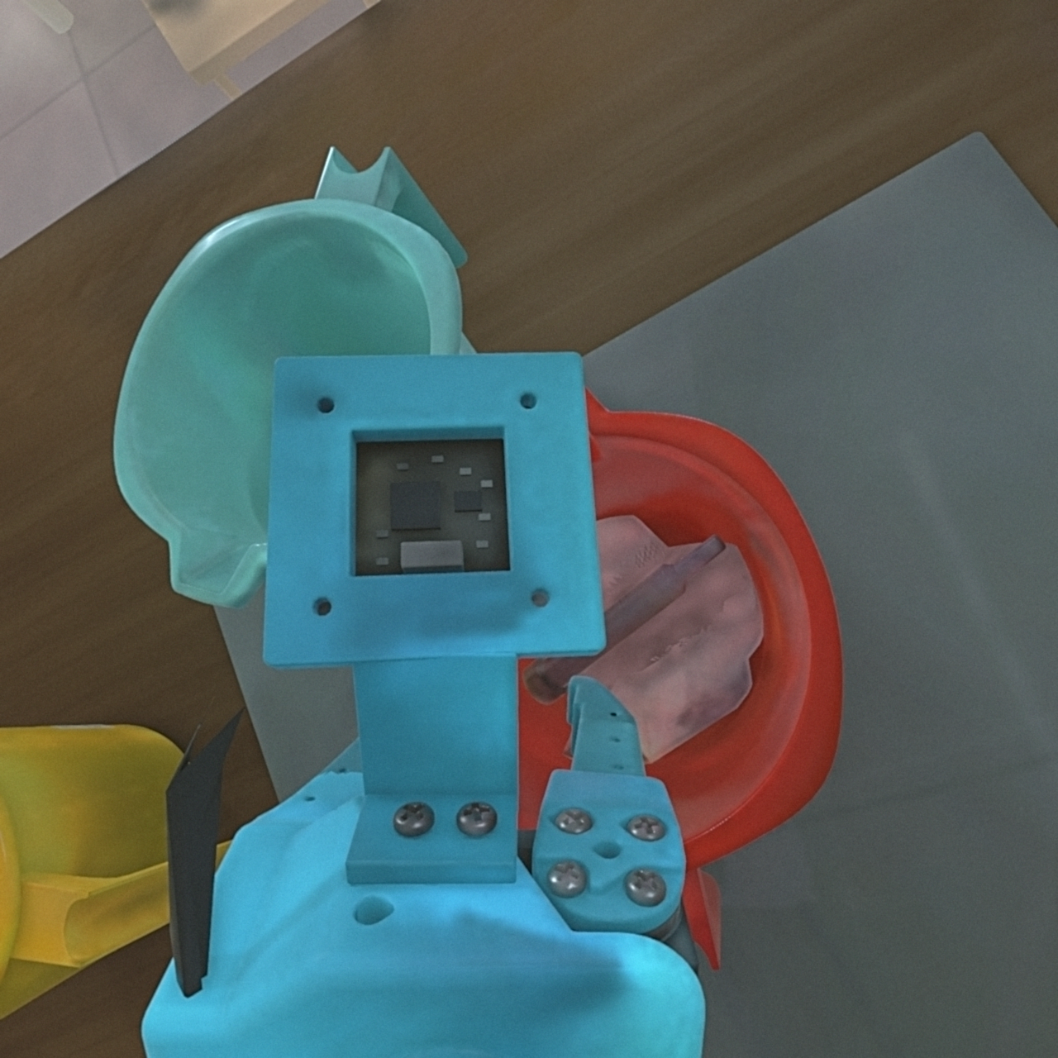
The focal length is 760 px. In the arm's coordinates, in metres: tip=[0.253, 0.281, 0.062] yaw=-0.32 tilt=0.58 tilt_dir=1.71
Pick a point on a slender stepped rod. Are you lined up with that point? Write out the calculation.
Slender stepped rod: pixel (540, 676)
Going straight down, the gripper lands at: (599, 669)
Gap right in the image ≈ -0.018 m
Gap up in the image ≈ -0.003 m
Image right, in the arm's axes = (cos(yaw), sin(yaw)) = (cos(-0.32), sin(-0.32)) = (0.949, -0.315)
Image up, in the arm's axes = (-sin(yaw), cos(yaw)) = (0.315, 0.949)
Move = gap right × image right + gap up × image up = -0.018 × (0.949, -0.315) + (-0.003) × (0.315, 0.949) = (-0.018, 0.003) m
Target = tip + move = (0.253, 0.281) + (-0.018, 0.003) = (0.235, 0.284) m
Length of the move = √((-0.018)² + 0.003²) = 0.018 m
Lined up (within 0.02 m)? 0.018 < 0.02, so yes
